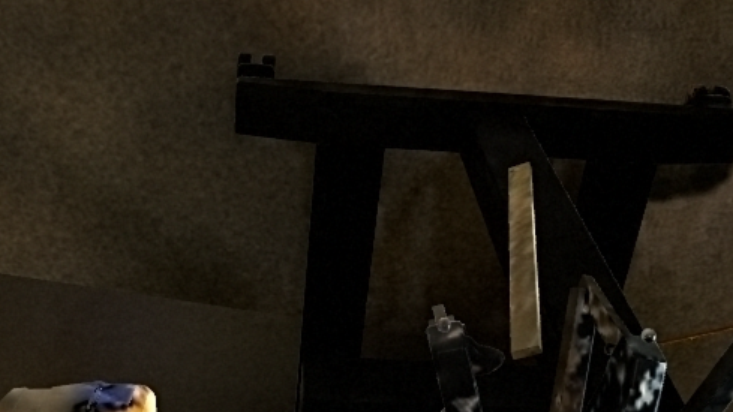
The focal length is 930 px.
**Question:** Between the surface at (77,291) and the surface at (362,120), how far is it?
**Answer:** About 0.50m.

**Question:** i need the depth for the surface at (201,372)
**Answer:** About 1.35m.

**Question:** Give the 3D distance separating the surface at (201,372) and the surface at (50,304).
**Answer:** About 0.24m.

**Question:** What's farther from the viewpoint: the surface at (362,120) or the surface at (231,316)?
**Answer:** The surface at (231,316).

